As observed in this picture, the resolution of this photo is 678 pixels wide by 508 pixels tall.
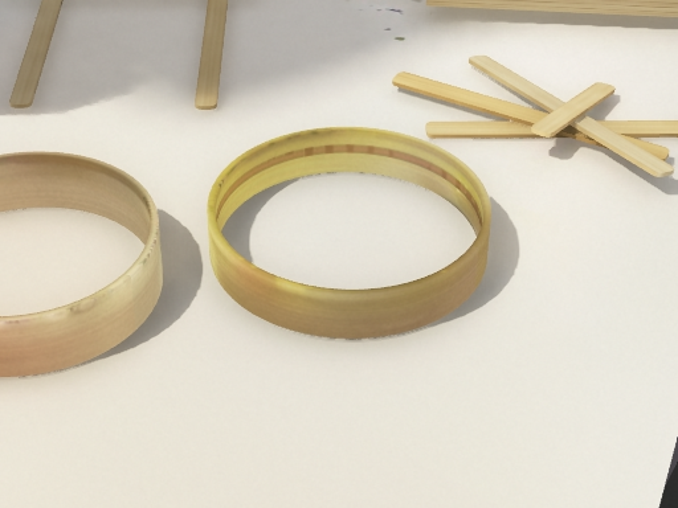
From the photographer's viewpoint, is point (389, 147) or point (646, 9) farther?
point (646, 9)

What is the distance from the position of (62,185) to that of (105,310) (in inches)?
3.09

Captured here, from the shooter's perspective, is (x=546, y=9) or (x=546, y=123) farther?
(x=546, y=9)

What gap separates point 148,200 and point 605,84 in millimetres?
200

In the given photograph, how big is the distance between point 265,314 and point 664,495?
3.157ft

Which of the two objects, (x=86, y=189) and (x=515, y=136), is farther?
(x=515, y=136)

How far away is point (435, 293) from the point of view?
1.440 feet

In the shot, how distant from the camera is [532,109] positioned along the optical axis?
1.771ft

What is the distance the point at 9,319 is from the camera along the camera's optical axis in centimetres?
41.2

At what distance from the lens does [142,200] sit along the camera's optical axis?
46.3cm

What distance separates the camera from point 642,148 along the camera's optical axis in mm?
511

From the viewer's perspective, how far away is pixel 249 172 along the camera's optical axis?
0.49m

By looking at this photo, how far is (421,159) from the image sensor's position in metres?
0.50

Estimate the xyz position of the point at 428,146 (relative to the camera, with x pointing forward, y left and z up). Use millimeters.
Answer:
(494, -32, 38)

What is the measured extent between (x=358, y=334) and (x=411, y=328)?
1.7 cm

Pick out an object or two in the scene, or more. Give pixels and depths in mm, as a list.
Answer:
- beige tape roll (113, 316): 429 mm
- yellow tape roll (260, 290): 440 mm
- tan popsicle stick (513, 131): 532 mm
- short popsicle stick (572, 111): 528 mm

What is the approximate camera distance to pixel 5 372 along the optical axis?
0.42m

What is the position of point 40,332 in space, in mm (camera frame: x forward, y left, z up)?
(416, 89, -23)
